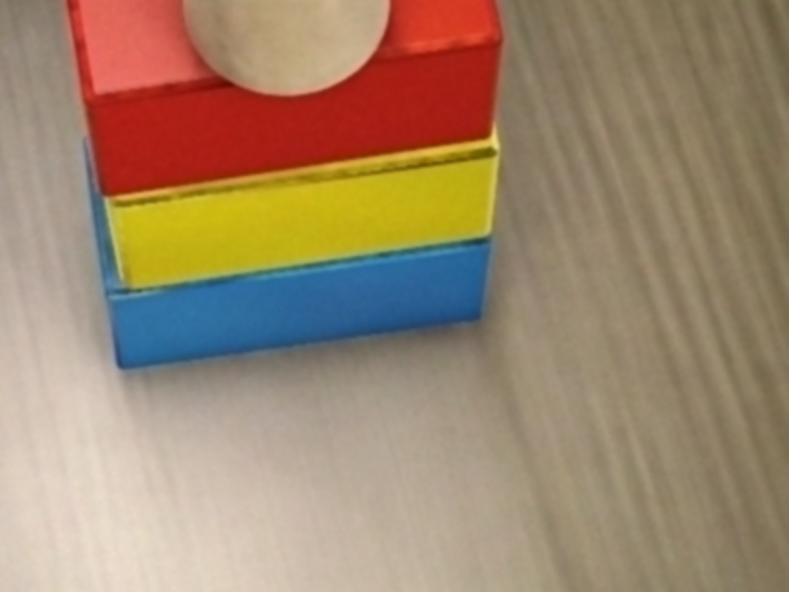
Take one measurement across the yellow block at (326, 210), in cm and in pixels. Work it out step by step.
Physical size ≈ 5.9 cm
Edges: (114, 252), (496, 178)
Apparent size = √((496 − 114)² + (252 − 178)²) = 389 px
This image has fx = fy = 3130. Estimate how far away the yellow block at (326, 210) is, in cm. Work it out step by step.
Depth = focal length × physical size ÷ apparent size = 3130 × 5.9 ÷ 389 = 47.5 cm
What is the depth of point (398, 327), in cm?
51.9
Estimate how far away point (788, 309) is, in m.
0.521
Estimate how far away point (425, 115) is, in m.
0.458
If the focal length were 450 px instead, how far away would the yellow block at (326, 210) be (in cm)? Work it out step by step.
Depth = focal length × physical size ÷ apparent size = 450 × 5.9 ÷ 389 = 6.8 cm
